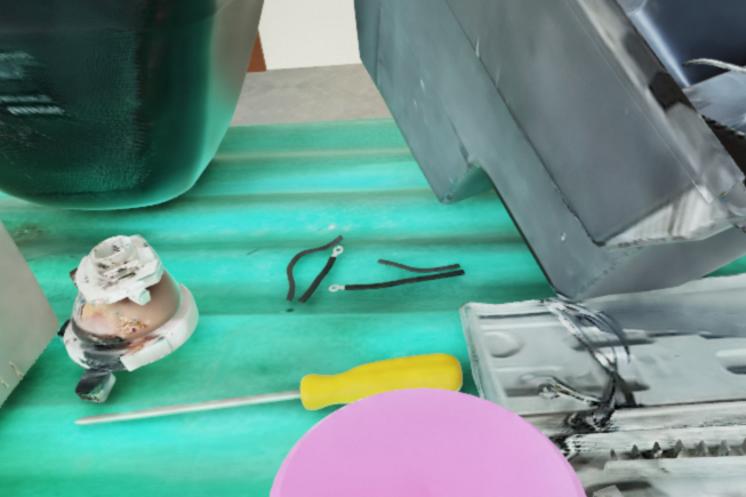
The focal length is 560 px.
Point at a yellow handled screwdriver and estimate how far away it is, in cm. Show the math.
Position in the image: (415, 377)
Endpoints: (76, 420), (461, 370)
Span in the image = √((461 − 76)² + (420 − 370)²) = 388 px
True span ≈ 24.9 cm
Distance = focal length × true span / span in the image = 560 × 24.9 / 388 = 35.9 cm
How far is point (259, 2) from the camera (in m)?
0.603
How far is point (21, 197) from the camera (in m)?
0.540
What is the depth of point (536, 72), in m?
0.246
